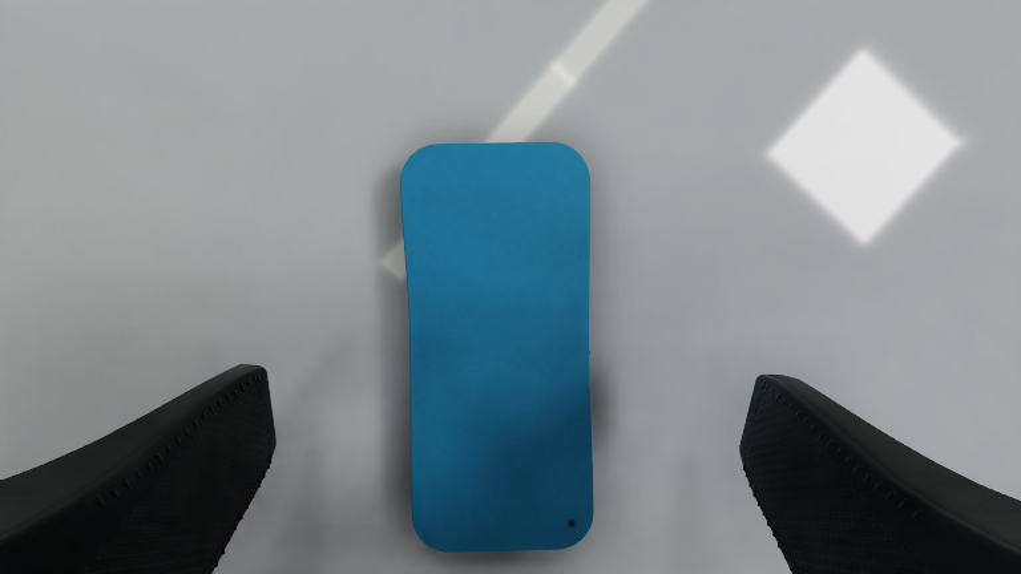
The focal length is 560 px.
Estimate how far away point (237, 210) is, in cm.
15.9
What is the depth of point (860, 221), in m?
0.162
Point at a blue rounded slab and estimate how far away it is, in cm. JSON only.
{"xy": [521, 221], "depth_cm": 14.4}
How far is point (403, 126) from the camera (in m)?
0.158
